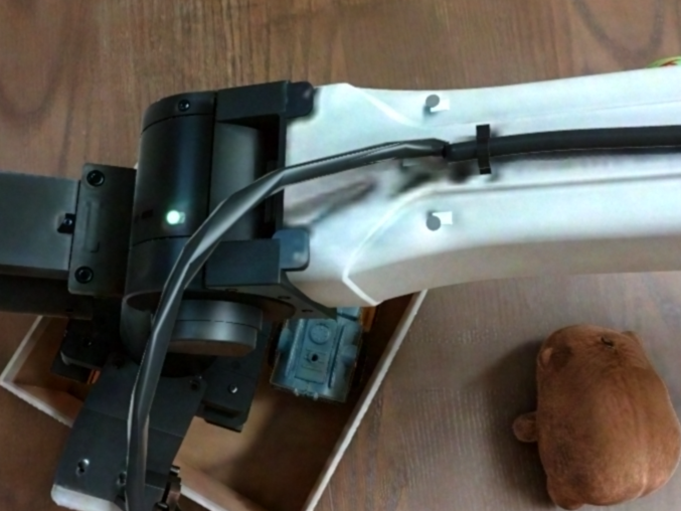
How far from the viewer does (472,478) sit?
478 millimetres

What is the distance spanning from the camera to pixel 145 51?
0.551 m

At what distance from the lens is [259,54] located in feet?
1.809

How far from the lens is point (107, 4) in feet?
1.838

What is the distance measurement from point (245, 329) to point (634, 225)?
0.118 m

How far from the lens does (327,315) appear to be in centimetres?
24.7

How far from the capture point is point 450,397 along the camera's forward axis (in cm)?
49.0

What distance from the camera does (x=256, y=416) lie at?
0.482 m

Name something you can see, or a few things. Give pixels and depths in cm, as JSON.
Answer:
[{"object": "brown animal toy", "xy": [614, 401], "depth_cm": 40.9}]

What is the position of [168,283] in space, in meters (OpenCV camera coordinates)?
(-0.039, 0.006, 0.161)

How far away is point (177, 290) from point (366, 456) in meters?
0.347

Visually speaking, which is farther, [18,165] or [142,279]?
[18,165]

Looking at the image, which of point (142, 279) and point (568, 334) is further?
point (568, 334)

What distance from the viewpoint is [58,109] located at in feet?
1.765

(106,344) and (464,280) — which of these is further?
(106,344)

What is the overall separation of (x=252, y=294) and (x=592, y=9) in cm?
45.7

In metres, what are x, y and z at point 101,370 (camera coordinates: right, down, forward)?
(-0.120, 0.058, 0.356)

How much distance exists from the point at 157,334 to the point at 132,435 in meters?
0.022
